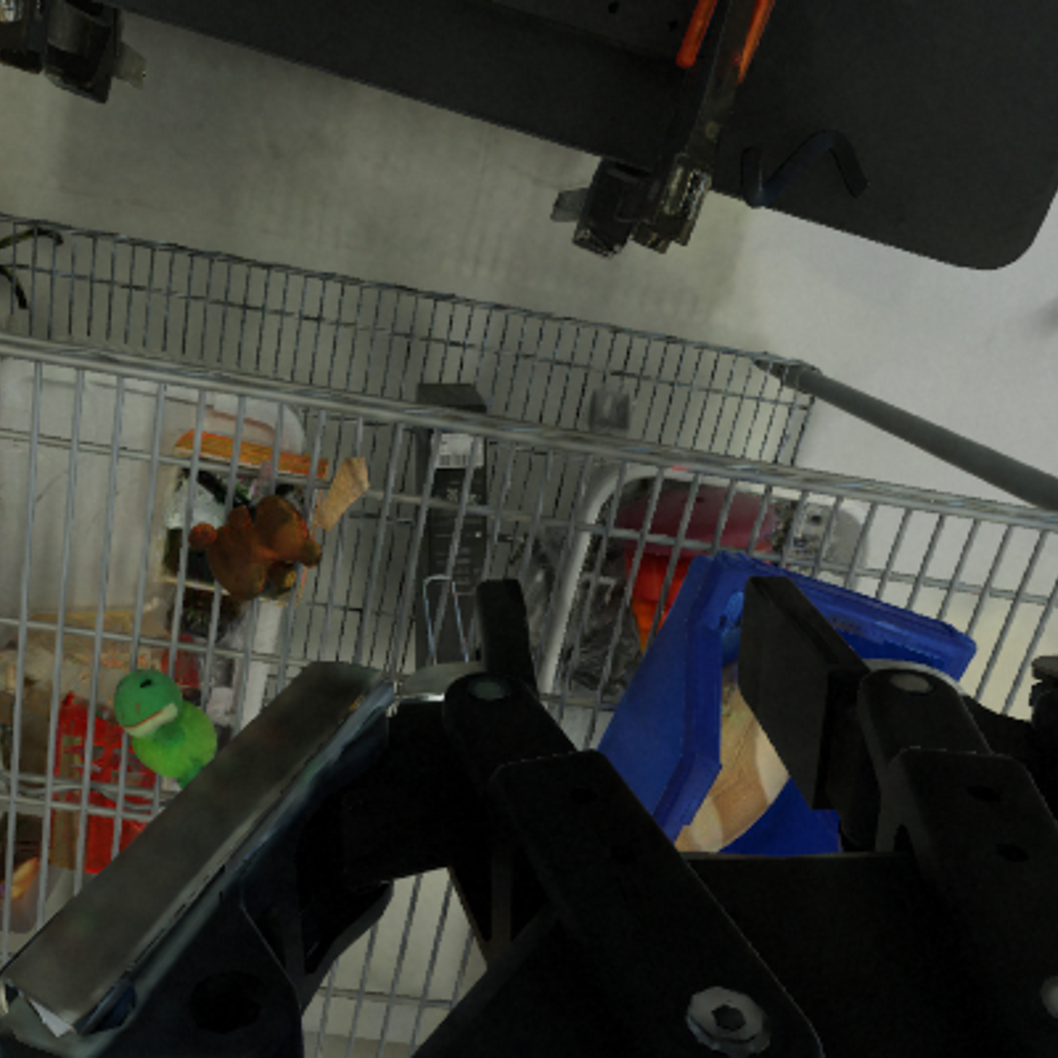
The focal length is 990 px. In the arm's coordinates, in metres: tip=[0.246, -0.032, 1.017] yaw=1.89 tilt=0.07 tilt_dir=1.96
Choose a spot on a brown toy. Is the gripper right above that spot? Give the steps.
Brown toy: at (286, 535)
Where the gripper would land: (401, 251)
Error right in the picture ≈ -0.087 m
Error up in the picture ≈ -0.090 m
Picture right, in the arm's axes = (cos(yaw), sin(yaw)) = (cos(1.89), sin(1.89)) = (-0.314, 0.949)
Picture up, in the arm's axes = (-sin(yaw), cos(yaw)) = (-0.949, -0.314)
Move = error right · picture right + error up · picture up = -0.087 · (-0.314, 0.949) + (-0.090) · (-0.949, -0.314) = (0.113, -0.054) m
New position = tip + move = (0.246, -0.032) + (0.113, -0.054) = (0.359, -0.086) m
Distance to move = √(0.113² + (-0.054)²) = 0.125 m
Lined up (within 0.02 m)? 0.125 ≥ 0.02, so no
